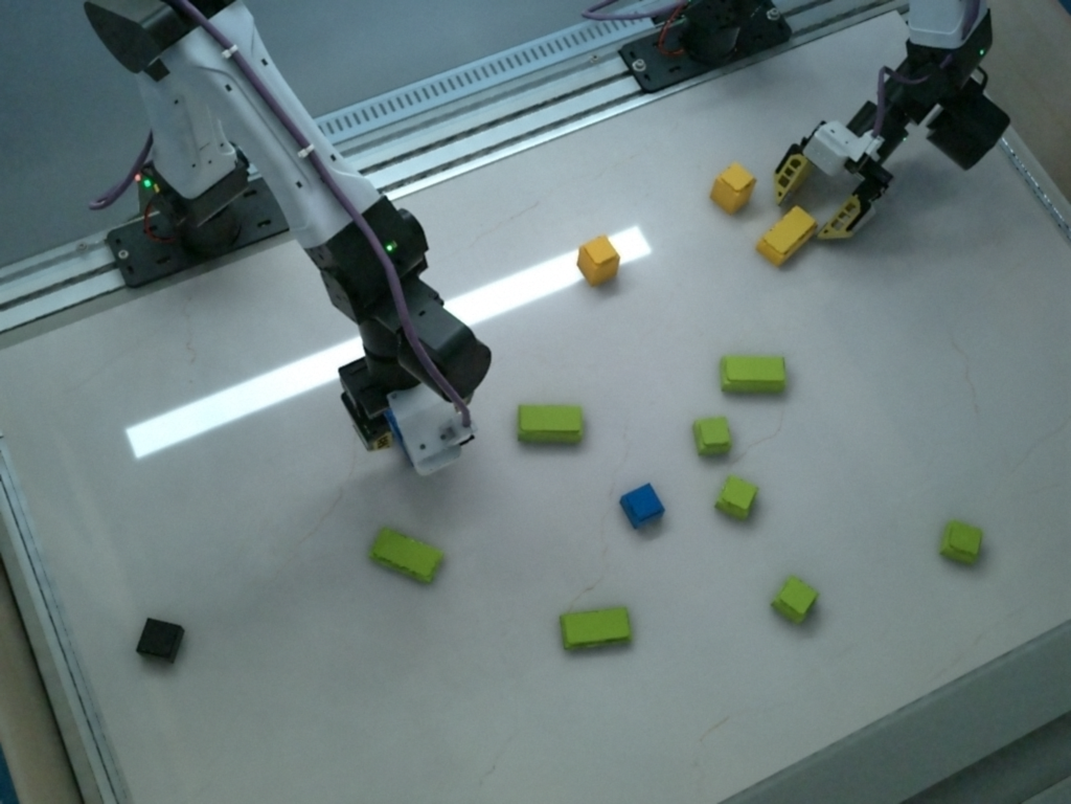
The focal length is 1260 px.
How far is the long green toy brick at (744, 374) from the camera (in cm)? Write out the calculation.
Real size: about 6.6 cm
Edge pixels: (719, 374), (785, 374)
Size in the image = 785 - 719 = 66 px
Depth = focal length * real size / size in the image = 1260 * 6.6 / 66 = 126.0 cm
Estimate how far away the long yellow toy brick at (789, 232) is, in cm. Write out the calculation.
Real size: about 6.5 cm
Edge pixels: (765, 257), (808, 214)
Size in the image = sqrt((808 - 765)^2 + (257 - 214)^2) = 61 px
Depth = focal length * real size / size in the image = 1260 * 6.5 / 61 = 134.3 cm
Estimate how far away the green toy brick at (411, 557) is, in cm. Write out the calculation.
Real size: about 6.3 cm
Edge pixels: (375, 542), (437, 568)
Size in the image = sqrt((437 - 375)^2 + (568 - 542)^2) = 67 px
Depth = focal length * real size / size in the image = 1260 * 6.3 / 67 = 118.5 cm
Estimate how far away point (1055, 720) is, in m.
0.214
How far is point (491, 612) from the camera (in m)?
1.180
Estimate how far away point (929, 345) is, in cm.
132.3
